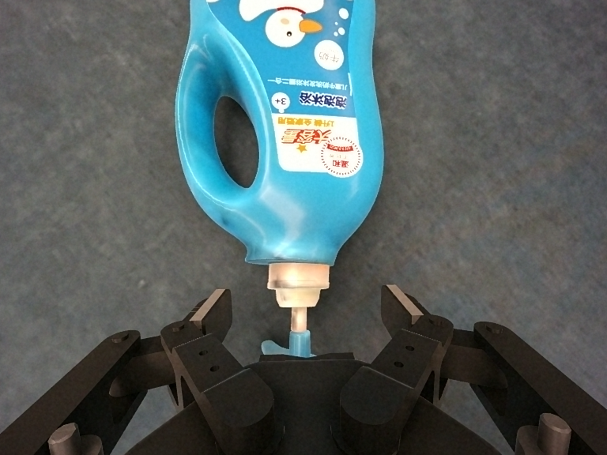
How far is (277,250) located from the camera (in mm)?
133

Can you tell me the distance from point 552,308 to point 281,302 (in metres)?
0.21

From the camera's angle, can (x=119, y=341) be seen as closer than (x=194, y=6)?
Yes

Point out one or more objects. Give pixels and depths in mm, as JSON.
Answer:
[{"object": "blue detergent bottle", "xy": [329, 76], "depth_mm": 148}]

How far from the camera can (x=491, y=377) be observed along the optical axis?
0.295ft

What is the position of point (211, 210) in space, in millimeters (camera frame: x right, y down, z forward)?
(-52, -10, 144)

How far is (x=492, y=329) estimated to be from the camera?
0.09m

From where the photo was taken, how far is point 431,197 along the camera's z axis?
0.21m

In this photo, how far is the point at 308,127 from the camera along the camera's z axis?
0.14m

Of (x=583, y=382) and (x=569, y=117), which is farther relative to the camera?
(x=569, y=117)

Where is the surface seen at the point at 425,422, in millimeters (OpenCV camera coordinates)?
(28, 45, 58)

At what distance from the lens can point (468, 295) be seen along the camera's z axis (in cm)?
19.3

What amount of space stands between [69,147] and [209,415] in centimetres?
26.1

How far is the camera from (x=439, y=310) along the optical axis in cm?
19.1

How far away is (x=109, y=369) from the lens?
3.05 inches

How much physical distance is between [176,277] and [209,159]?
0.10 m

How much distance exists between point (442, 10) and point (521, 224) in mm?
214

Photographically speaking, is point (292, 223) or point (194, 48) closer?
point (292, 223)
